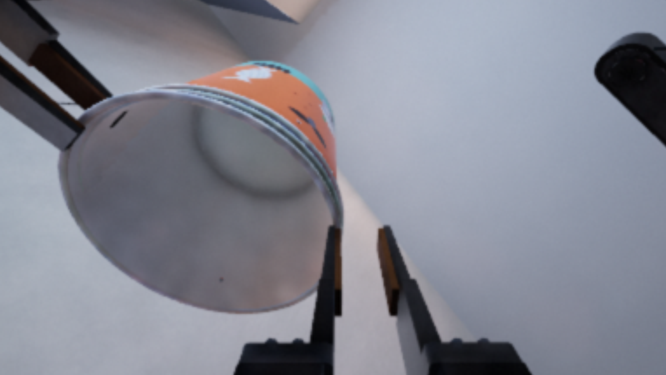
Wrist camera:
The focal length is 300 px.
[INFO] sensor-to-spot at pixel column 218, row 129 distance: 282 millimeters
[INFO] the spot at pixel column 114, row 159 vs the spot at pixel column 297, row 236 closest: the spot at pixel column 114, row 159
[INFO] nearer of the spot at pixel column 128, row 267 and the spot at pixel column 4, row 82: the spot at pixel column 4, row 82
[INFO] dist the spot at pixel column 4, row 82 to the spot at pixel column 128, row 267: 132 millimeters
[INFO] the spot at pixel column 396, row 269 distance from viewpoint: 135 millimeters
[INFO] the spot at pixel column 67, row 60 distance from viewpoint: 154 millimeters
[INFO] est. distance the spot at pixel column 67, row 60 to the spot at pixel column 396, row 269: 198 millimeters
